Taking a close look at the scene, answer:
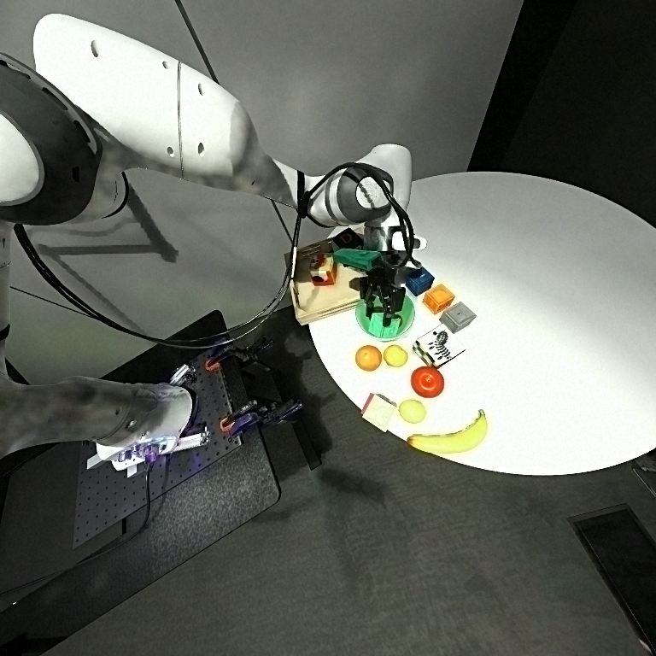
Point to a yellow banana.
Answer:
(445, 444)

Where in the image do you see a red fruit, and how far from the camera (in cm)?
(430, 385), 46.5 cm

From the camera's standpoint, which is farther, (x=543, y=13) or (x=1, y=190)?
(x=543, y=13)

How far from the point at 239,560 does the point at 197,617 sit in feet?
0.935

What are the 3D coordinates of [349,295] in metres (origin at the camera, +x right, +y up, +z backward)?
(0.072, 0.105, -0.689)

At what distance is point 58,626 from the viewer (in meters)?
0.443

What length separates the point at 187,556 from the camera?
0.446m

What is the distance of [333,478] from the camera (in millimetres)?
1119

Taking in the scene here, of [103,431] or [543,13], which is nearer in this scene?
[103,431]

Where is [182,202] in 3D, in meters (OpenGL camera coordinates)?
(-0.590, 0.511, -0.847)

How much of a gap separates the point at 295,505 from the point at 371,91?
1.827 metres

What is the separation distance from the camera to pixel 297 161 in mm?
840

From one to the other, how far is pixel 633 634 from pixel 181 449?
1648 mm

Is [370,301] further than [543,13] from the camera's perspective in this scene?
No

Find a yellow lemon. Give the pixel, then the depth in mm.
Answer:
[415,407], 470 mm

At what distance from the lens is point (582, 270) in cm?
56.8

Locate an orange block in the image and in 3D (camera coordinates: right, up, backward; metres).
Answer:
(432, 296), at (0.288, 0.086, -0.576)

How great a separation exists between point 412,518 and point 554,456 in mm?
849

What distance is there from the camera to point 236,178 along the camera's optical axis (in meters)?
0.280

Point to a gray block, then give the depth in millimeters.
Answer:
(453,314), 541 millimeters

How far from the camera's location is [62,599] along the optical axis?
0.463 m

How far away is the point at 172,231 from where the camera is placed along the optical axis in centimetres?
93.5
